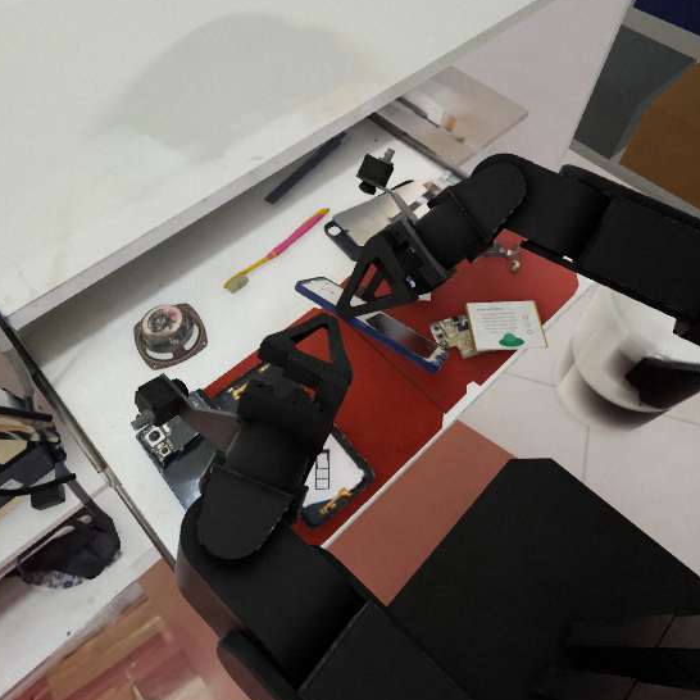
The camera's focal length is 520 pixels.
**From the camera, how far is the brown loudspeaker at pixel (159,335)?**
0.582 m

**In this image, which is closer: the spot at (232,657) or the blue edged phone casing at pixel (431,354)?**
The spot at (232,657)

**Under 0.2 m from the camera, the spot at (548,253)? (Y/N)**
N

